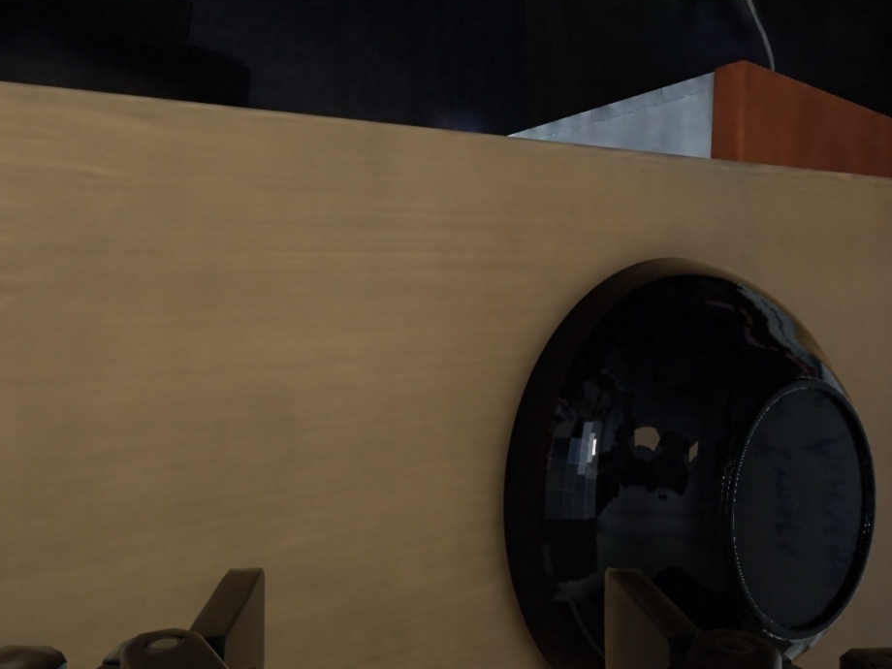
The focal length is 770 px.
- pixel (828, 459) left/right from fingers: 0.16 m to the right
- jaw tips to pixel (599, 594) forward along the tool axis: 0.11 m
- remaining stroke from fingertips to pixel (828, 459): 0.14 m
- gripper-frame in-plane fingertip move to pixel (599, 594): 0.07 m to the right, 0.04 m down
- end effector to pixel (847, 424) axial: 0.15 m
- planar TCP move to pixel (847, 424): 0.18 m to the right, 0.02 m up
